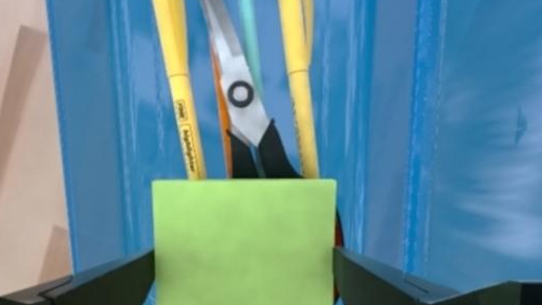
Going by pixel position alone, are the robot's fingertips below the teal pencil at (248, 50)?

yes

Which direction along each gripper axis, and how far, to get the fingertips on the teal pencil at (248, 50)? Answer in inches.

0.0 inches to the right, 3.8 inches up, 0.8 inches forward

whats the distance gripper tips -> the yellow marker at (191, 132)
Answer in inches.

2.6 inches

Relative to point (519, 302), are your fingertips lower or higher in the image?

higher

